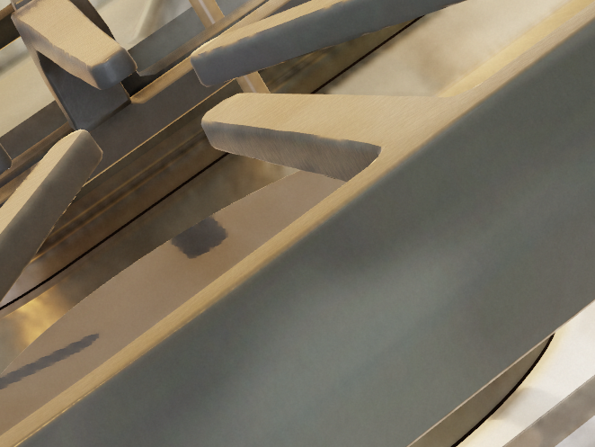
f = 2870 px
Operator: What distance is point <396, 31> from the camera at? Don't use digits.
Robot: six hundred eighty-two millimetres
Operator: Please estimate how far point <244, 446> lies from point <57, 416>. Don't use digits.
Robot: nineteen millimetres
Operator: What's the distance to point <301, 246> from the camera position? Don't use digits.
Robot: two hundred ninety-three millimetres
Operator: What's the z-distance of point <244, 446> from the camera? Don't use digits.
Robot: two hundred eighty-four millimetres
